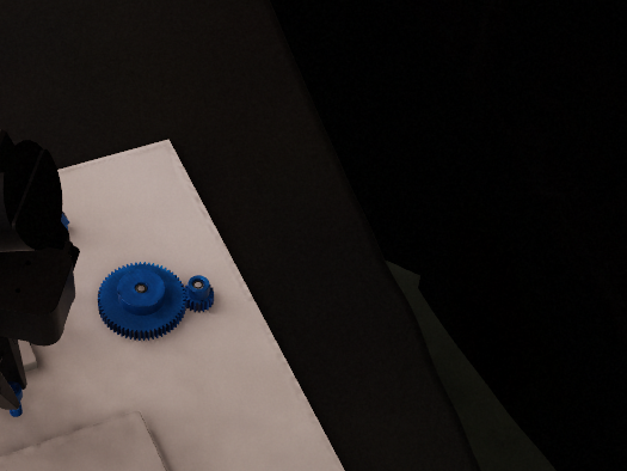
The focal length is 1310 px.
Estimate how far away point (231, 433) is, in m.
0.89
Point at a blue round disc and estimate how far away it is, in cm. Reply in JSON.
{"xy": [164, 292], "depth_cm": 92.1}
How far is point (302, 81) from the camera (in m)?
1.09
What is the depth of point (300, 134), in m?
1.05
